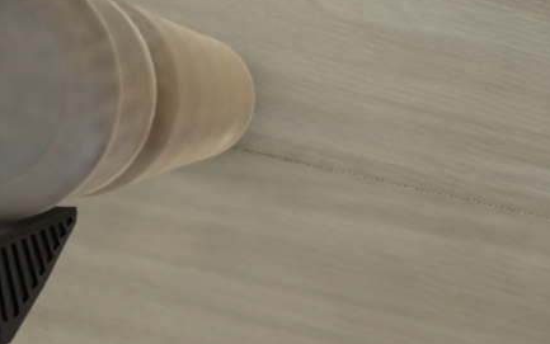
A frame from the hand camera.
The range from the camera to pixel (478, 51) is 39.0cm.
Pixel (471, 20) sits 38.9cm from the camera.
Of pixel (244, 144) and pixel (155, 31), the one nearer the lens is pixel (155, 31).
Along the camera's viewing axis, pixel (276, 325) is 41.3cm out.
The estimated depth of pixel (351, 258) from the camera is 40.6cm.
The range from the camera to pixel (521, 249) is 39.5cm.
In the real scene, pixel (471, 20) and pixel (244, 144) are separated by 14.3cm, point to point.
